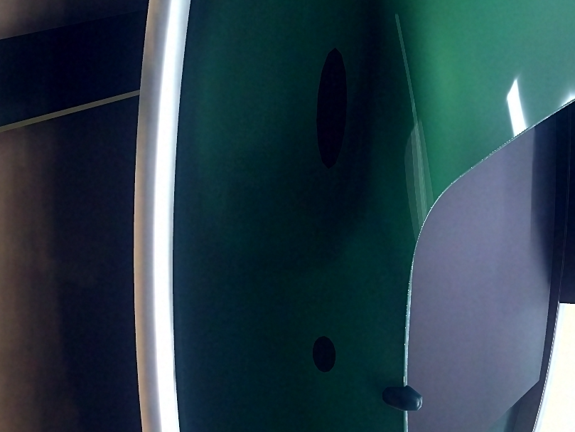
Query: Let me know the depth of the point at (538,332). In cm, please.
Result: About 24 cm.
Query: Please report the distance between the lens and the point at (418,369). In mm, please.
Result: About 197 mm.
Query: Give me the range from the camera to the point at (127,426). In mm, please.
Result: About 179 mm.
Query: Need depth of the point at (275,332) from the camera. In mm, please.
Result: About 129 mm.
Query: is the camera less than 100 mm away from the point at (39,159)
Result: No.
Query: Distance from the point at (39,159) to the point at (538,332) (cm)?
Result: About 14 cm.
